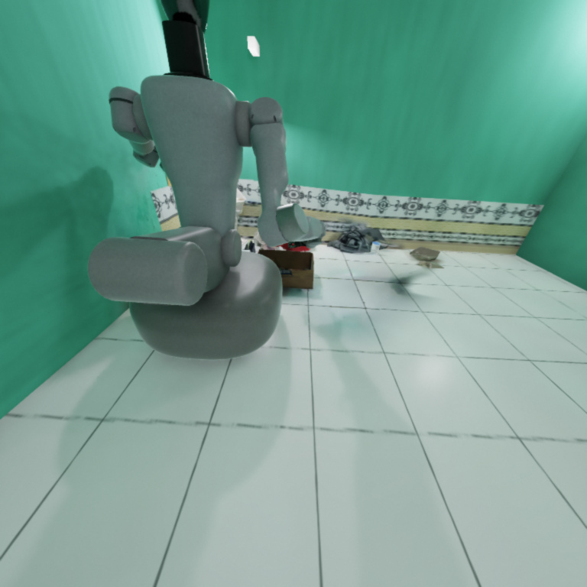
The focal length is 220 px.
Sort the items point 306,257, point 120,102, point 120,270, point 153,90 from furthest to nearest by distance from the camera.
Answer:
point 306,257 > point 120,102 > point 153,90 > point 120,270

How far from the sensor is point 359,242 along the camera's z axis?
1.831 meters

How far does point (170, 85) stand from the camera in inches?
21.35

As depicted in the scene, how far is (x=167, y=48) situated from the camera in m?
0.558

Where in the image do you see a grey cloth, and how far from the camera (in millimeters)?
[354,245], 1830 millimeters

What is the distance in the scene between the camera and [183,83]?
541 mm

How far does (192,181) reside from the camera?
0.662 m

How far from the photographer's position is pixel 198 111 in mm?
567

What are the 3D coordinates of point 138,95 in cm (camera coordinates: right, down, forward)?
(-44.6, -57.2, 62.5)

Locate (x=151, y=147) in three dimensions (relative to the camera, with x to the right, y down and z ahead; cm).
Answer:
(-55.4, -56.9, 84.7)

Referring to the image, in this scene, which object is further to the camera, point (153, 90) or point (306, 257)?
point (306, 257)

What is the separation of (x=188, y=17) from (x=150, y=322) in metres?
0.816

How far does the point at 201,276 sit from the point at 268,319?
0.310m

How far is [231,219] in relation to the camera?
0.786m

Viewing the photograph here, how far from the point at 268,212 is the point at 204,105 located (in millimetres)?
334

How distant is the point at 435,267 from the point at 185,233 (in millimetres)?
1760

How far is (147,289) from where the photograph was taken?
1.474 feet

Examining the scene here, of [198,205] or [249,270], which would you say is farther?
[249,270]
